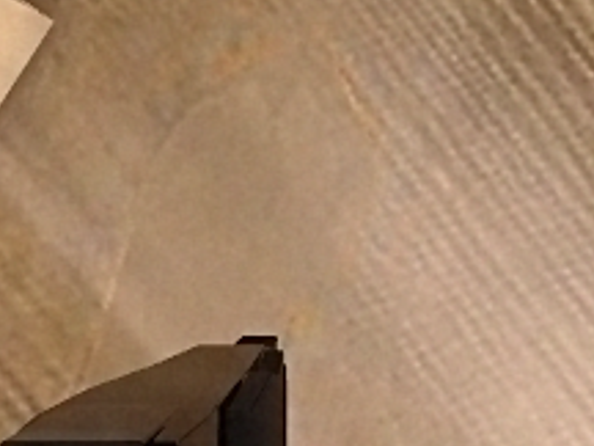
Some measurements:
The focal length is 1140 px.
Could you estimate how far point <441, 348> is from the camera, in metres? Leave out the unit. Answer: 0.261
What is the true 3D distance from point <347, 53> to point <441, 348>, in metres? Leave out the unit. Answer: 0.071
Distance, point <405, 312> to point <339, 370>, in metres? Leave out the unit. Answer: 0.020
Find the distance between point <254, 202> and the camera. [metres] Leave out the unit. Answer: 0.264
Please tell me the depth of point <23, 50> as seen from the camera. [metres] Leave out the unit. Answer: 0.264
